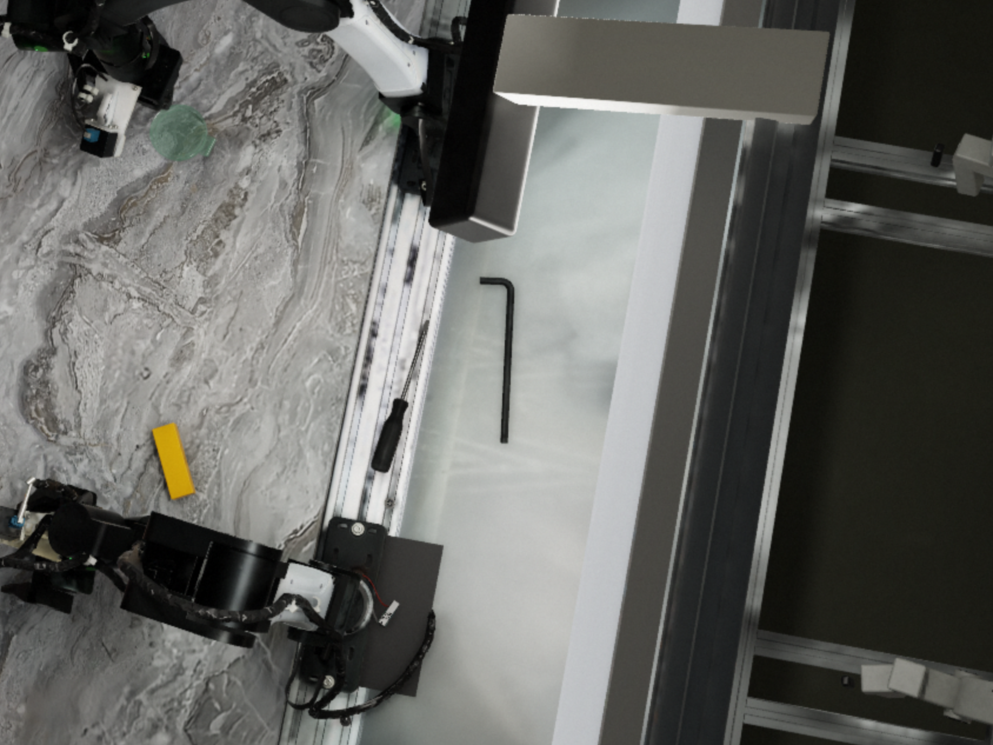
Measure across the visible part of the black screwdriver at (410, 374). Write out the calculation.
Real size ≈ 19.3 cm
Opposite edges: (378, 471), (428, 320)
Apparent size = √((428 - 378)² + (471 - 320)²) = 159 px
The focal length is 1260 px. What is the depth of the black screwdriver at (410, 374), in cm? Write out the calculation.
Depth = focal length × real size / apparent size = 1260 × 19.3 / 159 = 152.9 cm
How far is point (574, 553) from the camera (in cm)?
148.9
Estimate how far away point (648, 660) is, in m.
0.589
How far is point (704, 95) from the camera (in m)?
0.571
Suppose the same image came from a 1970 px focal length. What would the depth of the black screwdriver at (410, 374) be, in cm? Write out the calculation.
Depth = focal length × real size / apparent size = 1970 × 19.3 / 159 = 239.1 cm
